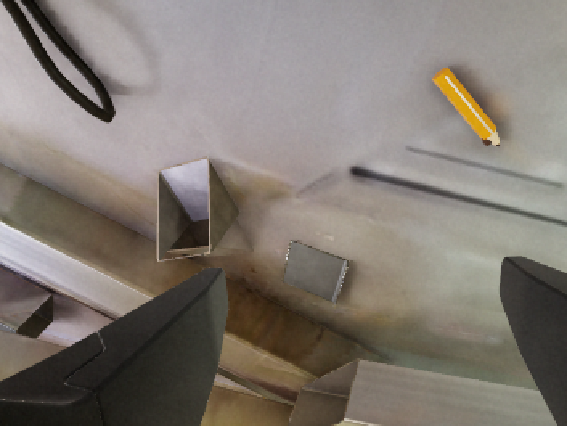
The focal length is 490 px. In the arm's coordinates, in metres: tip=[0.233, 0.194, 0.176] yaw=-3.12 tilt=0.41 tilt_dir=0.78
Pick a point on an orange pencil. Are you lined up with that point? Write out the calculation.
Orange pencil: pixel (447, 76)
Spot straight below the gripper: (441, 44)
Offset right in the picture: about 0.005 m
Offset up in the picture: about -0.013 m
Picture right, in the arm's axes = (cos(yaw), sin(yaw)) = (cos(-3.12), sin(-3.12)) = (-1.000, -0.022)
Picture up, in the arm's axes = (-sin(yaw), cos(yaw)) = (0.022, -1.000)
Move = offset right * picture right + offset up * picture up = 0.005 * (-1.000, -0.022) + (-0.013) * (0.022, -1.000) = (-0.005, 0.013) m
Goal = tip + move = (0.233, 0.194) + (-0.005, 0.013) = (0.228, 0.207) m
Distance to move = sqrt((-0.005)^2 + 0.013^2) = 0.014 m
Lined up (within 0.02 m)? 0.014 < 0.02, so yes
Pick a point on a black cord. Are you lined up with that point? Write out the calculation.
Black cord: pixel (12, 8)
Spot straight below the gripper: (441, 44)
Offset right in the picture: about -0.233 m
Offset up in the picture: about 0.014 m
Picture right, in the arm's axes = (cos(yaw), sin(yaw)) = (cos(-3.12), sin(-3.12)) = (-1.000, -0.022)
Picture up, in the arm's axes = (-sin(yaw), cos(yaw)) = (0.022, -1.000)
Move = offset right * picture right + offset up * picture up = -0.233 * (-1.000, -0.022) + 0.014 * (0.022, -1.000) = (0.233, -0.009) m
Goal = tip + move = (0.233, 0.194) + (0.233, -0.009) = (0.466, 0.185) m
Distance to move = sqrt(0.233^2 + (-0.009)^2) = 0.233 m
Lined up (within 0.02 m)? 0.233 >= 0.02, so no
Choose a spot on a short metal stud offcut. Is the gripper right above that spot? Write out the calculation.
Short metal stud offcut: pixel (188, 182)
Spot straight below the gripper: (441, 44)
Offset right in the picture: about -0.164 m
Offset up in the picture: about -0.106 m
Picture right, in the arm's axes = (cos(yaw), sin(yaw)) = (cos(-3.12), sin(-3.12)) = (-1.000, -0.022)
Picture up, in the arm's axes = (-sin(yaw), cos(yaw)) = (0.022, -1.000)
Move = offset right * picture right + offset up * picture up = -0.164 * (-1.000, -0.022) + (-0.106) * (0.022, -1.000) = (0.162, 0.110) m
Goal = tip + move = (0.233, 0.194) + (0.162, 0.110) = (0.395, 0.304) m
Distance to move = sqrt(0.162^2 + 0.110^2) = 0.196 m
Lined up (within 0.02 m)? 0.196 >= 0.02, so no
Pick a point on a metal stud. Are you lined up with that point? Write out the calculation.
Metal stud: pixel (383, 399)
Spot straight below the gripper: (441, 44)
Offset right in the picture: about -0.009 m
Offset up in the picture: about -0.197 m
Picture right, in the arm's axes = (cos(yaw), sin(yaw)) = (cos(-3.12), sin(-3.12)) = (-1.000, -0.022)
Picture up, in the arm's axes = (-sin(yaw), cos(yaw)) = (0.022, -1.000)
Move = offset right * picture right + offset up * picture up = -0.009 * (-1.000, -0.022) + (-0.197) * (0.022, -1.000) = (0.005, 0.197) m
Goal = tip + move = (0.233, 0.194) + (0.005, 0.197) = (0.238, 0.391) m
Distance to move = sqrt(0.005^2 + 0.197^2) = 0.197 m
Lined up (within 0.02 m)? 0.197 >= 0.02, so no
